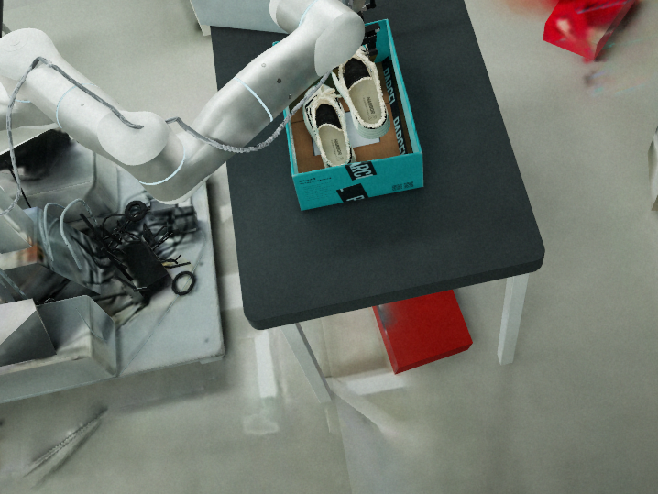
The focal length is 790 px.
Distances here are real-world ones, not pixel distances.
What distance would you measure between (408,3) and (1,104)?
111.1cm

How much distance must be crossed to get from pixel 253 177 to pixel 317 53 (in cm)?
63.3

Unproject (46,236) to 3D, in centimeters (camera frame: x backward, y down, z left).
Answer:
(-242.0, -3.4, 86.2)

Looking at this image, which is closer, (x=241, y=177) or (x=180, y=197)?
(x=180, y=197)

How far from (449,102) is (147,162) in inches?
37.09

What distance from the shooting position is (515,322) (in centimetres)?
213.9

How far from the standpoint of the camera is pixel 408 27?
210.9cm

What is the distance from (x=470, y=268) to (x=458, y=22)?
71.9cm

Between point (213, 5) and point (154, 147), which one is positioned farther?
point (213, 5)

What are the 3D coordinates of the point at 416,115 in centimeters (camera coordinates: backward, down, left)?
(-197.6, -32.9, -21.8)

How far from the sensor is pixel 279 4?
4.676 feet

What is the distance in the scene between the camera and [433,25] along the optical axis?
6.892 ft

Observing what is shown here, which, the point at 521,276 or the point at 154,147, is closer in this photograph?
the point at 154,147

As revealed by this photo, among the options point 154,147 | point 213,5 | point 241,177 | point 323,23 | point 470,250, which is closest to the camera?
point 154,147

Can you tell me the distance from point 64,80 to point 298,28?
42.6 centimetres

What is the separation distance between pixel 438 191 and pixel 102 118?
0.838 metres

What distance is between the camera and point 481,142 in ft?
6.271

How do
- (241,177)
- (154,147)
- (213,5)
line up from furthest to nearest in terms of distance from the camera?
(213,5) → (241,177) → (154,147)

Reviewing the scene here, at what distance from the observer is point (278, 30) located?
2158mm

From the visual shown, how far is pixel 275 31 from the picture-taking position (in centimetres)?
216.4

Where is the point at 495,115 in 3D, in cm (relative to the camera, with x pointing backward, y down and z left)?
(-194.2, -32.3, -40.7)

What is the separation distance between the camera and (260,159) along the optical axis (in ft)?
6.497

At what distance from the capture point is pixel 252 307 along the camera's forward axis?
1.797 meters
